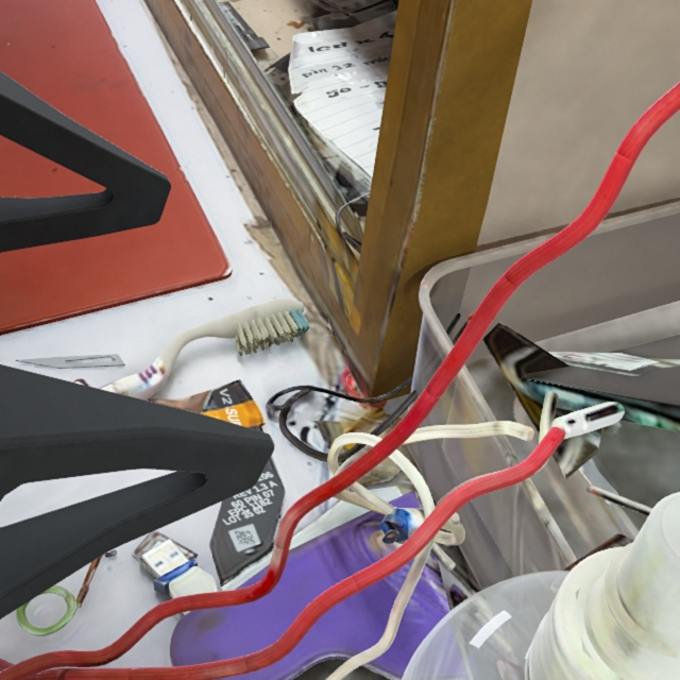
(1) Check the photo: how much farther is the point at x=380, y=491 than the red cable located at x=271, y=657?
Solution: ~4.5 in.
(2) Need depth of the small white usb connector located at x=159, y=563 from the camera.
Solution: ~13.3 in.
(3) How far away does the point at x=381, y=313 sit from the point where this was shot?
Solution: ~14.2 in.
(4) In this picture, how far from the camera is the point at x=543, y=497?
Solution: ~12.5 in.
(5) What distance is the point at x=75, y=190 from the camera at?
Solution: ~18.4 in.
